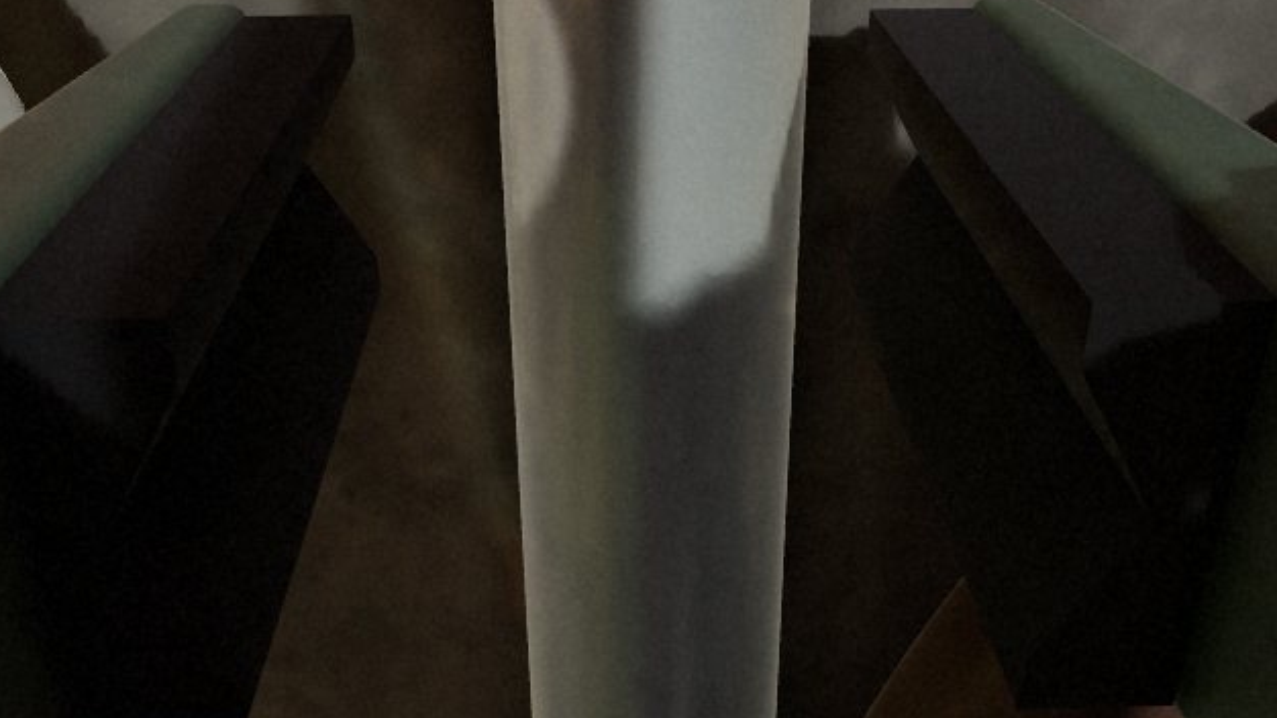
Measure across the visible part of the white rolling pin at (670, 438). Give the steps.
Real span ≈ 2.6 cm
Edges: (516, 438), (789, 438)
Span in the image = 789 - 516 = 273 px
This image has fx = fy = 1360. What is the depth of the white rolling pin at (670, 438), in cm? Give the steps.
Depth = focal length × real span / span in the image = 1360 × 2.6 / 273 = 13.0 cm
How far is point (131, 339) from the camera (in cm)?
5.3
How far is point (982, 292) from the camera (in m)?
0.083
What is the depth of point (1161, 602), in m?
0.062
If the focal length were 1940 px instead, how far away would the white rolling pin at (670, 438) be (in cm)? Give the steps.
Depth = focal length × real span / span in the image = 1940 × 2.6 / 273 = 18.5 cm
